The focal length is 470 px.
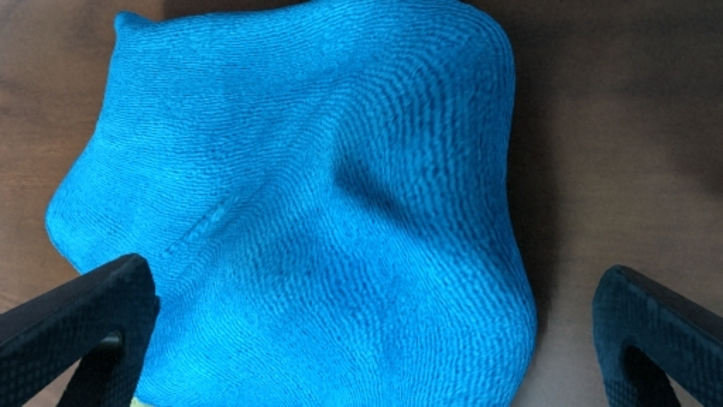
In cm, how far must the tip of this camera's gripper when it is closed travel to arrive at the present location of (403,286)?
3.8

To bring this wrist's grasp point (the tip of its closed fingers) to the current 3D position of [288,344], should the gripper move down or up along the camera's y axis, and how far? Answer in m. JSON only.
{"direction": "down", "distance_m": 0.026}

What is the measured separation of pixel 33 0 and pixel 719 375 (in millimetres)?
351

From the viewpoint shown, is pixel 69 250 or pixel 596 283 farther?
pixel 69 250

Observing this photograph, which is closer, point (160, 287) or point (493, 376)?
point (493, 376)

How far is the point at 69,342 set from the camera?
7.0 centimetres

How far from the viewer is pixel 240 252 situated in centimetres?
14.1

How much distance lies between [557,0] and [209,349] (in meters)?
0.15

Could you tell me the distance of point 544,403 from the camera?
14.3 cm

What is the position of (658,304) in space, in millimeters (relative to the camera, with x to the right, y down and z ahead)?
(47, 16, 74)

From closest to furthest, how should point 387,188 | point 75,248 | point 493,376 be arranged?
1. point 387,188
2. point 493,376
3. point 75,248

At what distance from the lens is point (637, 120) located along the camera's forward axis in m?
0.13

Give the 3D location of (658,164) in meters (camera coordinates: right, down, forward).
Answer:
(0.080, -0.010, 0.126)

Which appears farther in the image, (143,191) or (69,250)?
(69,250)

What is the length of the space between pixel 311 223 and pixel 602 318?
0.07 metres

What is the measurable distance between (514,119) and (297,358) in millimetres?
99

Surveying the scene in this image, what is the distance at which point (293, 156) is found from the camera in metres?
0.16

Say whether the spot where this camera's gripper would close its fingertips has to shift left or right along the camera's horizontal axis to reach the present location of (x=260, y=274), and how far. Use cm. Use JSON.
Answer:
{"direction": "left", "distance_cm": 3.1}

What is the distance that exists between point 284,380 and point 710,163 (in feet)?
0.45

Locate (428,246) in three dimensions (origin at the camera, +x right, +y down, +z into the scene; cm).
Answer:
(1.6, 1.0, 11.4)

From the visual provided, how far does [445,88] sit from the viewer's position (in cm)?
9.7

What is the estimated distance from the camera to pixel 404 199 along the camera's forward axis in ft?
0.36

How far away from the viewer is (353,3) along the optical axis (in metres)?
0.15

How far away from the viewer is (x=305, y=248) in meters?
0.13

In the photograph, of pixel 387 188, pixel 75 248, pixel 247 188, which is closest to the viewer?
pixel 387 188

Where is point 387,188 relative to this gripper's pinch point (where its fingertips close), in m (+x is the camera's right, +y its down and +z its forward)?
(0.004, -0.020, 0.018)

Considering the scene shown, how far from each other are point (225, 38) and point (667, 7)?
134 millimetres
